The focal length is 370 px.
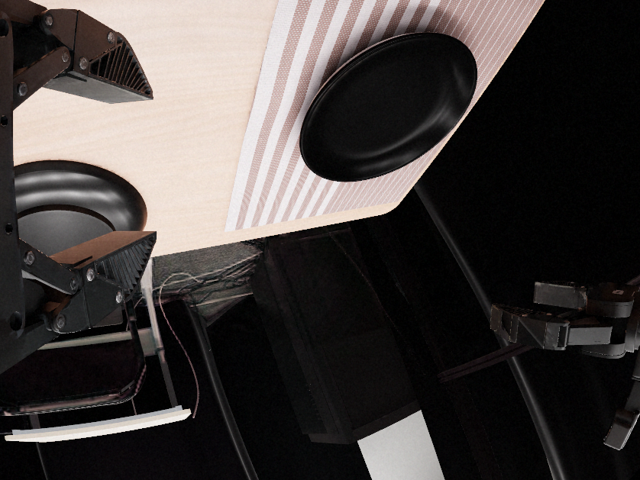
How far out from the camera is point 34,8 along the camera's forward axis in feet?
0.24

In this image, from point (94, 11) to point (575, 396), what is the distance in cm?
144.2

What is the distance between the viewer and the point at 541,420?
113.6cm

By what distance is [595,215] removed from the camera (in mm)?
832

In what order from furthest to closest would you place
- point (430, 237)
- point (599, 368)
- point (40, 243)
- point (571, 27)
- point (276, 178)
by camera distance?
point (430, 237)
point (599, 368)
point (571, 27)
point (276, 178)
point (40, 243)

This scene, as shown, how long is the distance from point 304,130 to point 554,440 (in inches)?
56.30

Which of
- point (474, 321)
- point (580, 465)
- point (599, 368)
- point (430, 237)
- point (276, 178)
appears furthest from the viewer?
point (430, 237)

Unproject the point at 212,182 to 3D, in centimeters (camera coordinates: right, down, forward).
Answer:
(-11.7, -6.3, 38.6)

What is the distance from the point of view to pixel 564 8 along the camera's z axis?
75.0cm

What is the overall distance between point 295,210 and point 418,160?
0.20 meters

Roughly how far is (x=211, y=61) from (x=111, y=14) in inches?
3.49

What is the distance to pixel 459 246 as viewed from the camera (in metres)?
1.40

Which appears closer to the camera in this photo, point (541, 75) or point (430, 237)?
point (541, 75)

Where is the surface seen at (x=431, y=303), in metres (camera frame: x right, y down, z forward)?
(0.529, 0.301, 1.672)

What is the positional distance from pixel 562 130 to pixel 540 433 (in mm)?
1152

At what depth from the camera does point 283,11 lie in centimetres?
23.4

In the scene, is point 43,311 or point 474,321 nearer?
point 43,311

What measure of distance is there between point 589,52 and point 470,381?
1382mm

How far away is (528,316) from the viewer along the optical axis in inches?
11.40

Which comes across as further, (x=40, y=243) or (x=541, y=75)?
(x=541, y=75)

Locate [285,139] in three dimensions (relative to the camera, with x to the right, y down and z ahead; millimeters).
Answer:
(-35, -104, 368)

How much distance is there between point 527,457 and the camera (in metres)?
1.30

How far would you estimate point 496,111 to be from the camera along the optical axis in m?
1.06
